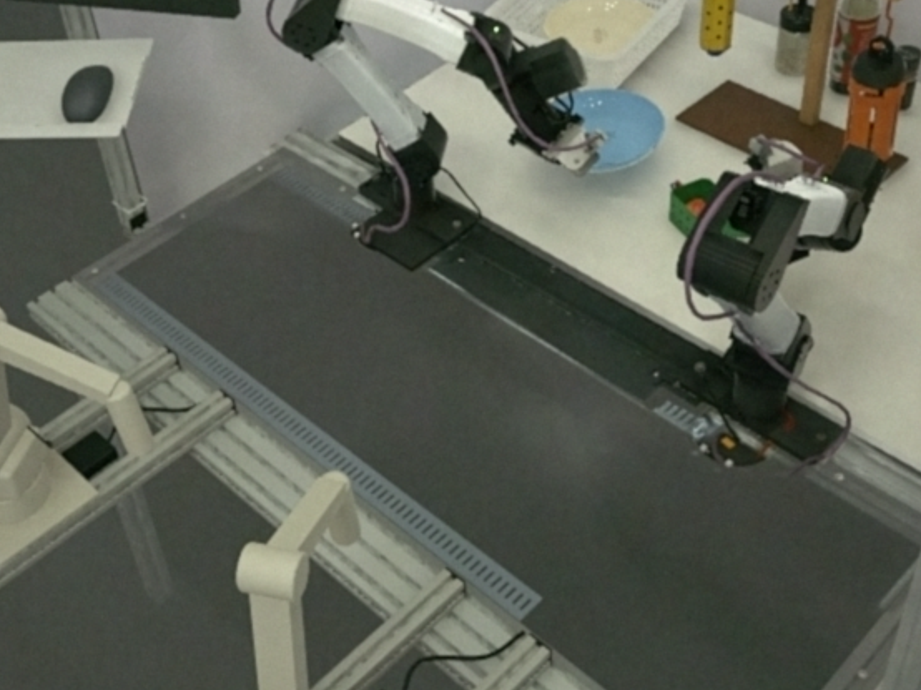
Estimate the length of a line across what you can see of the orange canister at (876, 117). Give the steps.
True size ≈ 7.5 cm
Endpoints: (847, 113), (897, 121)
Size in the image = √((897 - 847)² + (121 - 113)²) = 51 px
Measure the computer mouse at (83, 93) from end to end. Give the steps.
True size ≈ 6.1 cm
Endpoints: (61, 93), (110, 93)
Size in the image = 110 - 61 = 49 px
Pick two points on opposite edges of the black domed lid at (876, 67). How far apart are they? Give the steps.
True size ≈ 7.2 cm
Endpoints: (856, 81), (898, 53)
Size in the image = √((898 - 856)² + (81 - 53)²) = 50 px
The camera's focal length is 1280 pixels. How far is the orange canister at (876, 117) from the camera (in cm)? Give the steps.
Depth = focal length × true size / size in the image = 1280 × 7.5 / 51 = 188.2 cm
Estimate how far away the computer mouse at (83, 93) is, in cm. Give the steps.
Depth = focal length × true size / size in the image = 1280 × 6.1 / 49 = 159.3 cm
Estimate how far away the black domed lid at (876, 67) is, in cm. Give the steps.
Depth = focal length × true size / size in the image = 1280 × 7.2 / 50 = 184.3 cm
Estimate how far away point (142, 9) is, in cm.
162.7
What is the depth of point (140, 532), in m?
2.23
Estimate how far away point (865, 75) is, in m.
1.77
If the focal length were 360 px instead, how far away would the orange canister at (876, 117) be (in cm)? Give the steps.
Depth = focal length × true size / size in the image = 360 × 7.5 / 51 = 52.9 cm
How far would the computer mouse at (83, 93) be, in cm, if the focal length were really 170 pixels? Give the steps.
Depth = focal length × true size / size in the image = 170 × 6.1 / 49 = 21.2 cm
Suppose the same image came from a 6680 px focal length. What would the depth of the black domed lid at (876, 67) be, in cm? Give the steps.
Depth = focal length × true size / size in the image = 6680 × 7.2 / 50 = 961.9 cm
